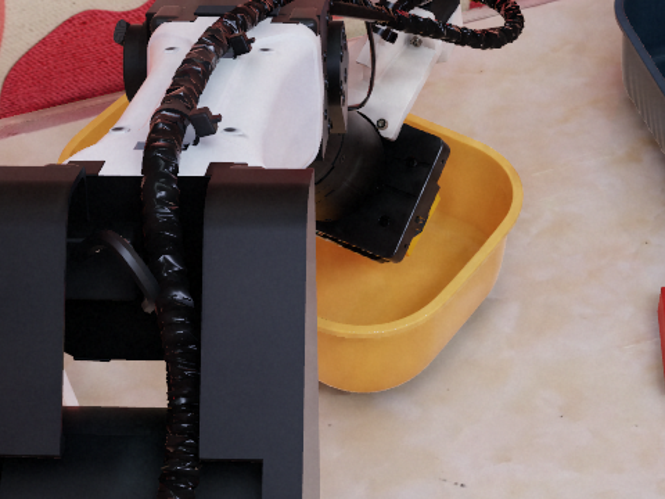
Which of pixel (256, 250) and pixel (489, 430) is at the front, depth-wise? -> pixel (256, 250)
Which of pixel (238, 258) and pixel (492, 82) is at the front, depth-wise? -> pixel (238, 258)
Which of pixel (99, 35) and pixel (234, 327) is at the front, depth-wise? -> pixel (234, 327)
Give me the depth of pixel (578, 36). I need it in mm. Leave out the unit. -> 1030
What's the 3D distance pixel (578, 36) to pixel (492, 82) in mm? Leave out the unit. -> 78
